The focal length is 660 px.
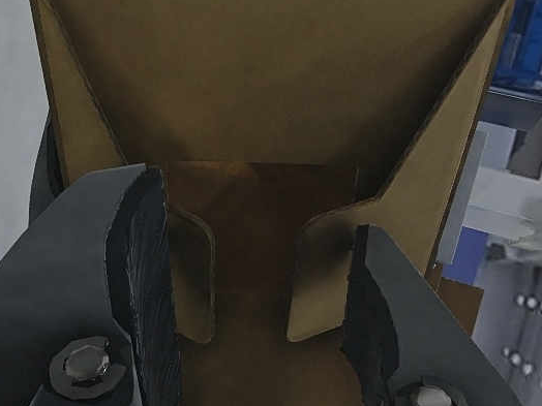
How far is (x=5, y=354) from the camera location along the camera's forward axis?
0.085 meters

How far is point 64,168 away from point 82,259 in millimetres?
56

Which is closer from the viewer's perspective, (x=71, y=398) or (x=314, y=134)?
(x=71, y=398)

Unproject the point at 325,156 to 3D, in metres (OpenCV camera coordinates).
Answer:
(0.011, -0.010, 0.137)

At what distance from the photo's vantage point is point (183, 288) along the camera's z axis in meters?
0.138

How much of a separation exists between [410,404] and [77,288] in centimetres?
4.4

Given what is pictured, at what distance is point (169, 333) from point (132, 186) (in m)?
0.034

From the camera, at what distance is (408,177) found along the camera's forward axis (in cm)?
12.8

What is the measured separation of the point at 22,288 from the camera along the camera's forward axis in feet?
0.272

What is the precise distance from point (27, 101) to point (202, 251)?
30.5cm

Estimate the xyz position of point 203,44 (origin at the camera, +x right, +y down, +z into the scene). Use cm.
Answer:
(-1.2, -2.9, 11.9)

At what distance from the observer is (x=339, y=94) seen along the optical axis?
0.127m

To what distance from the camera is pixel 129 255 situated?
89mm

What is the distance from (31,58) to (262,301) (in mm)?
288

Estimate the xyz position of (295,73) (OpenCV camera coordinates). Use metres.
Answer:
(0.005, -0.024, 0.124)

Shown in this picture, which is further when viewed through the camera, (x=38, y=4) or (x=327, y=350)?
(x=327, y=350)

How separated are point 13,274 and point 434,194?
0.085 metres

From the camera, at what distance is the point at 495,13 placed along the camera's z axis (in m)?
0.112

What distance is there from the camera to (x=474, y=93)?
122mm

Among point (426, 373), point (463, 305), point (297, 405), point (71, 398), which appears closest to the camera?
point (71, 398)

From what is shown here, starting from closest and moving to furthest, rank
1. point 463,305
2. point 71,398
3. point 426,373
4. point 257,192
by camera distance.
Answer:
point 71,398, point 426,373, point 257,192, point 463,305

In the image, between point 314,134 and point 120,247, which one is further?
point 314,134

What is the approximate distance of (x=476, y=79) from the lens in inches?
4.71
